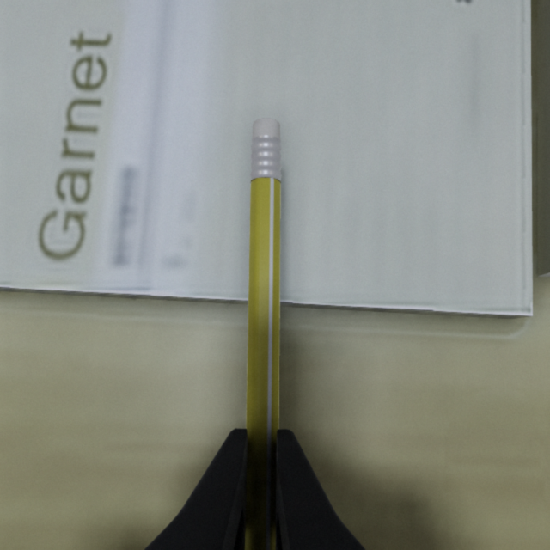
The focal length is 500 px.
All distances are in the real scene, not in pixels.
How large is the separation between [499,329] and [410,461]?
50mm

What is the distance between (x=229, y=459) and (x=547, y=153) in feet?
0.455

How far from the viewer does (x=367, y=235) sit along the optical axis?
5.85 inches

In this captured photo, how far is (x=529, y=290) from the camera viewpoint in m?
0.146

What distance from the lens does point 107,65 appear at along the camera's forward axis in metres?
0.157

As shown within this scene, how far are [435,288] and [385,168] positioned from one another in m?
0.039

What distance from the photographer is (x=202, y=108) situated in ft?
0.508

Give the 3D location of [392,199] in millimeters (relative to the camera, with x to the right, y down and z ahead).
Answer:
(35, -23, 150)

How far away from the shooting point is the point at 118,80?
0.156m

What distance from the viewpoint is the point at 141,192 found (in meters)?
0.151

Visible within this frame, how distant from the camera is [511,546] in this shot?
0.488 ft

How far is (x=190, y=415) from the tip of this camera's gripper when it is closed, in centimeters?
5.2

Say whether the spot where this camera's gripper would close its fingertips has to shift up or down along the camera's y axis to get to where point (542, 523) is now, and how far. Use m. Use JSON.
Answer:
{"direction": "down", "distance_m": 0.036}

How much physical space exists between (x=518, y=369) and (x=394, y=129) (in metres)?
0.085

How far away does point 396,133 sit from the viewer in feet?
0.503

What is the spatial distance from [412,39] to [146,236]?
104 millimetres

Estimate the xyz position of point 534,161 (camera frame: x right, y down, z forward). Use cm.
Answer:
(8.7, -3.8, 16.7)

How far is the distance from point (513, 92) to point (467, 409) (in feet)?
0.327

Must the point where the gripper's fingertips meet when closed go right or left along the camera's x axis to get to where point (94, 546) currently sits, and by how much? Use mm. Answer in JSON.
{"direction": "left", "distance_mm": 51}

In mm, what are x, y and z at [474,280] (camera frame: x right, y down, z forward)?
(59, 2, 147)

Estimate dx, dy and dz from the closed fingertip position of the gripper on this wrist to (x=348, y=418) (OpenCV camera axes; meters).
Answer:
(0.026, 0.006, 0.046)

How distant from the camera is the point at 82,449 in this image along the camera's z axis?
153 mm
